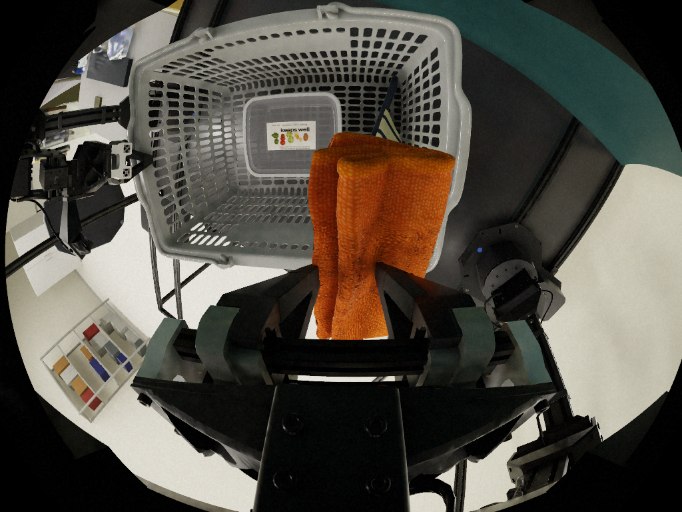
1. Need the closer of point 413,289 and point 359,52 to the camera.
The closer one is point 413,289.
2. What depth would a depth sensor at the camera report for the grey shopping basket seen at 454,117 in inches?
Somewhere near 9.6 in.
3. Need the camera-distance difference: point 505,241 minus point 473,27. (Unit: inches)
About 7.5 in further away.
4. the depth at the clear plastic food container seen at 300,133 in inches?
The clear plastic food container seen at 300,133 sits about 16.5 in away.
5. Along the viewing direction, how far away is point 224,1 in inches?
Roughly 15.0 in from the viewpoint.
